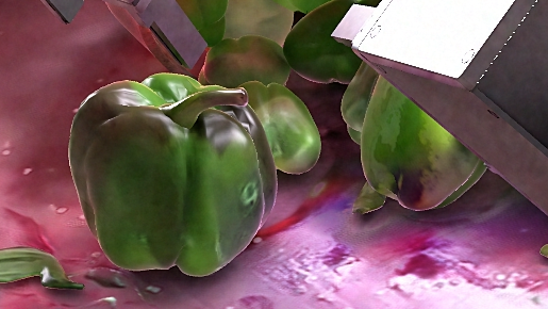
How wide does the green bell pepper at column 151, row 163 measure? A rough figure will do. Don't use digits.
ten centimetres
